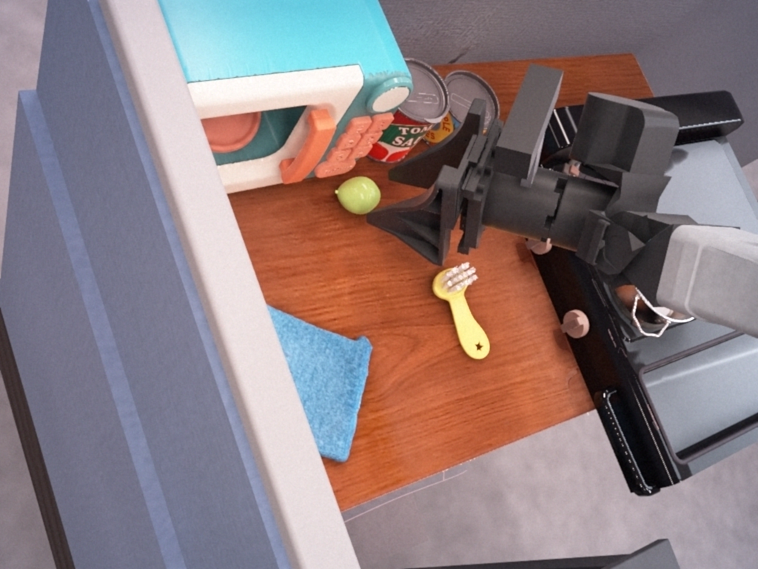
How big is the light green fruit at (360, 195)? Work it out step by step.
Real size ≈ 3.5 cm
Edge pixels: (345, 181), (373, 208)
Apparent size = √((373 − 345)² + (208 − 181)²) = 39 px
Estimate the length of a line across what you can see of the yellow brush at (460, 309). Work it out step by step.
Real size ≈ 8.4 cm
Edge pixels: (452, 268), (469, 356)
Apparent size = √((469 − 452)² + (356 − 268)²) = 90 px
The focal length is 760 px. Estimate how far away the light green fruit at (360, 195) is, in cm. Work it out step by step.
Distance from the camera = focal length × real size / apparent size = 760 × 3.5 / 39 = 68.2 cm
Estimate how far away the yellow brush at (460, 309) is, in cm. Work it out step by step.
Distance from the camera = focal length × real size / apparent size = 760 × 8.4 / 90 = 70.9 cm
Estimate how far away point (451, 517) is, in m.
1.493
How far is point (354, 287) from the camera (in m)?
0.684
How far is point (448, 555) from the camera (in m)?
1.462
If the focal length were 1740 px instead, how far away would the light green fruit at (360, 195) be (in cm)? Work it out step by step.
Distance from the camera = focal length × real size / apparent size = 1740 × 3.5 / 39 = 156.2 cm
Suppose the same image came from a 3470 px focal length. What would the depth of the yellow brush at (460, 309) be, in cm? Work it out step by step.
Distance from the camera = focal length × real size / apparent size = 3470 × 8.4 / 90 = 323.9 cm
